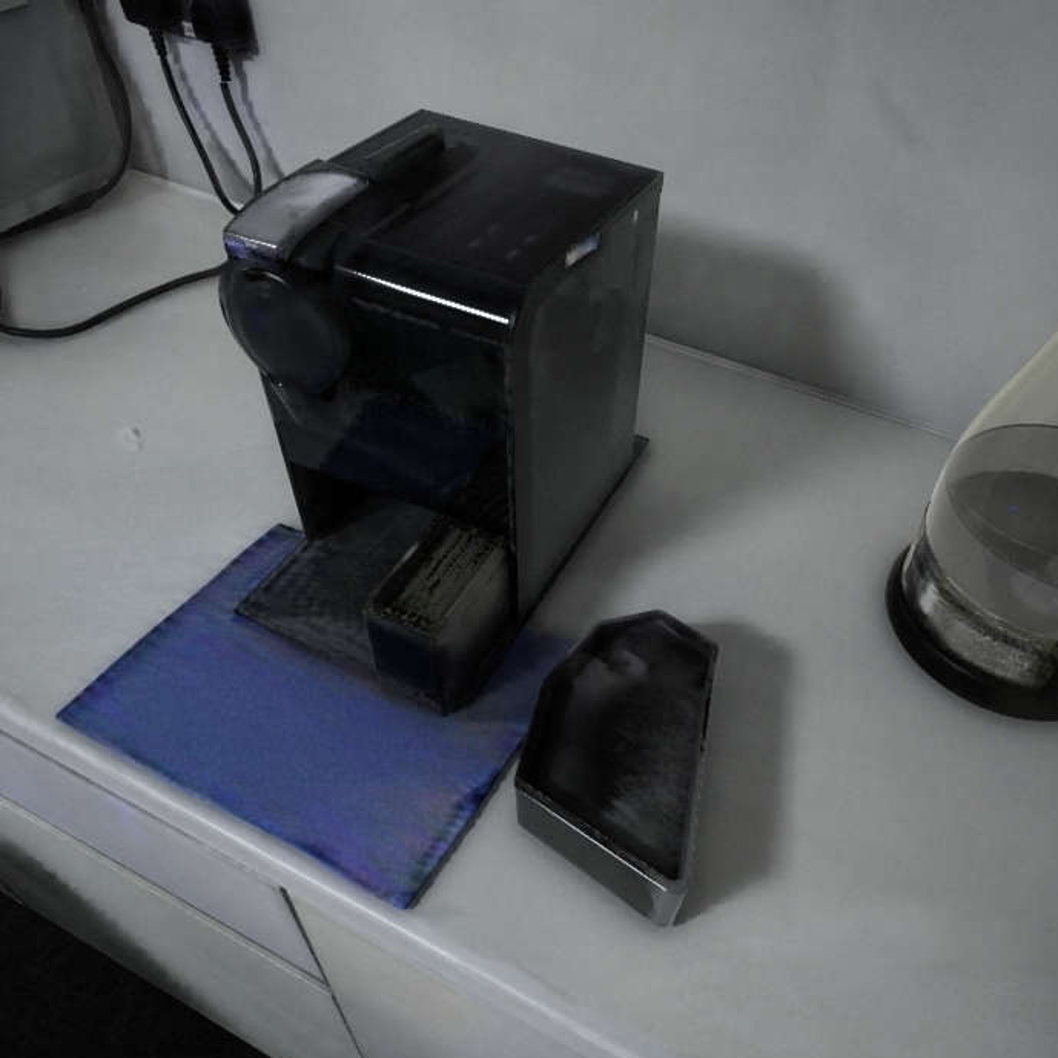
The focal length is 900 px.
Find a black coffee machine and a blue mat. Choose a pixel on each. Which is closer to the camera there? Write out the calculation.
Black coffee machine: pixel (435, 357), depth ~ 46.6 cm
Blue mat: pixel (218, 724), depth ~ 54.0 cm
Depths: 46.6 < 54.0
Closer to the camera: black coffee machine
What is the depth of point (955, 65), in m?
0.599
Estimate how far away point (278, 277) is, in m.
0.448
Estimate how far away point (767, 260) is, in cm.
74.8
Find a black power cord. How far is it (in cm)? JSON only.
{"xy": [65, 212], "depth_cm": 93.4}
